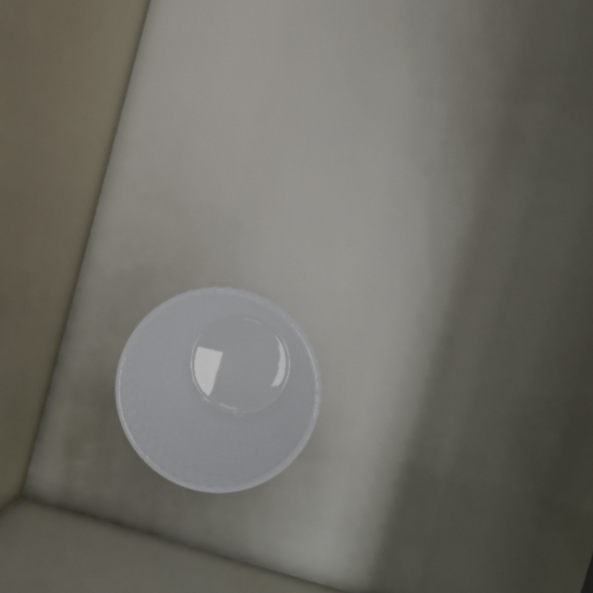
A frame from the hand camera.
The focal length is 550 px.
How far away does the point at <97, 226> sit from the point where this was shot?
I'd estimate 307 mm.
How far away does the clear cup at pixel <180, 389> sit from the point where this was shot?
I'd estimate 275 mm.
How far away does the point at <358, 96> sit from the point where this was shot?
I'd estimate 309 mm.
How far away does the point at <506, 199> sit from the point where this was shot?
I'd estimate 309 mm.
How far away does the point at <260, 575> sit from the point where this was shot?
I'd estimate 294 mm.
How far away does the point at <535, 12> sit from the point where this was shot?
I'd estimate 310 mm.
